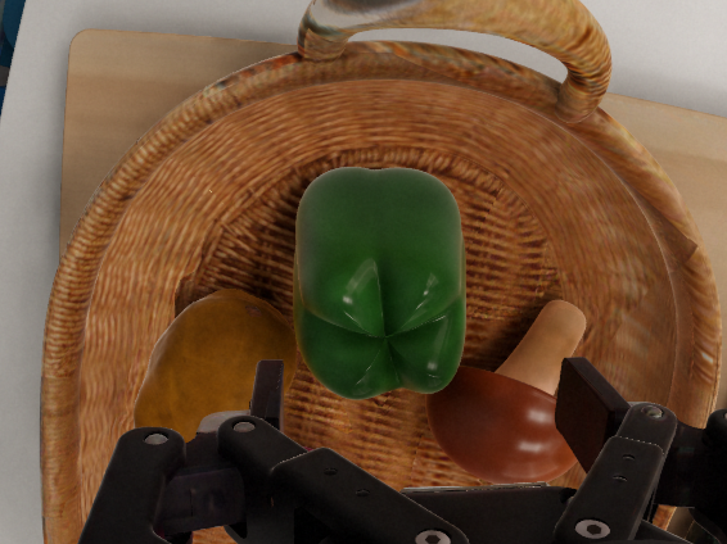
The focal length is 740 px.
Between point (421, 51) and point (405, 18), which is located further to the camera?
point (421, 51)

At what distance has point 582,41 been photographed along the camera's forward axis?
0.195 m

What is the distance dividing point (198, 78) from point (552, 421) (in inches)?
8.02

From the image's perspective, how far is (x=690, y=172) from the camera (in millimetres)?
314

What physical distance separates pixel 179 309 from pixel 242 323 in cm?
5.2

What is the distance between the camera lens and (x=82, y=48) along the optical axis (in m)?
0.302

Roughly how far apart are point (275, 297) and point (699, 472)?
20.7cm

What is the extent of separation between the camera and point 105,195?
9.50 inches

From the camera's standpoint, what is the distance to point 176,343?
28.2 centimetres

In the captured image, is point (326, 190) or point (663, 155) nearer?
point (326, 190)

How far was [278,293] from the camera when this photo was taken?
1.051 feet

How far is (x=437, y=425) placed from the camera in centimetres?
29.0

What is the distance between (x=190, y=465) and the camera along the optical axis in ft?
0.481

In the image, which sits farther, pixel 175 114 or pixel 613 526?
pixel 175 114

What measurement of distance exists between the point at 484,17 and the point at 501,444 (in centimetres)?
16.0

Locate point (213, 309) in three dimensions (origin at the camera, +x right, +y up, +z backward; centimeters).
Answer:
(-5.9, -1.5, -28.6)

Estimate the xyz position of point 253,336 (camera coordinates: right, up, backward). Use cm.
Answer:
(-4.3, -2.5, -28.5)
